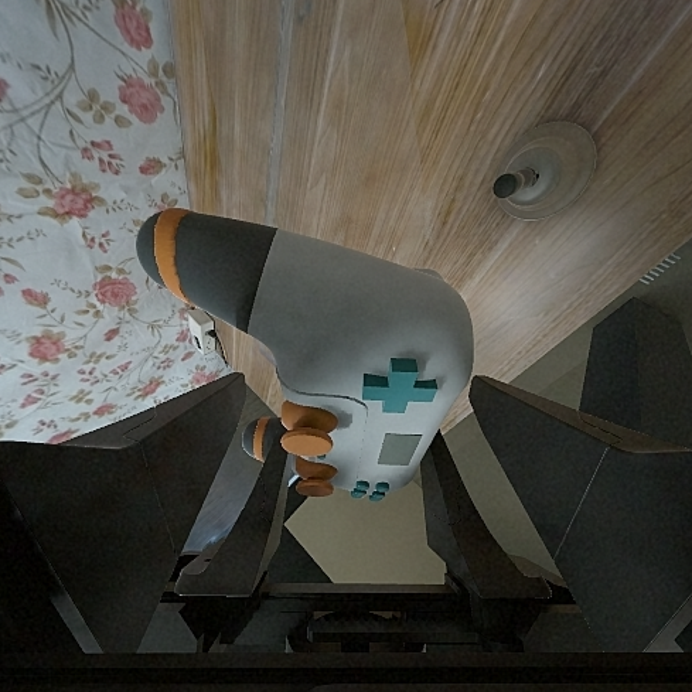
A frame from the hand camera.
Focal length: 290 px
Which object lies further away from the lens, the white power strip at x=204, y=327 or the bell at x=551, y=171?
The white power strip
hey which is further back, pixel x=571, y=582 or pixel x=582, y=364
Pixel x=582, y=364
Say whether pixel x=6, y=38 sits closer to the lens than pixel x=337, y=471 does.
No
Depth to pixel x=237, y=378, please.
9.9 cm
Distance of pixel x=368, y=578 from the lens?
160.5 cm
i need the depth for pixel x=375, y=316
7.4 cm
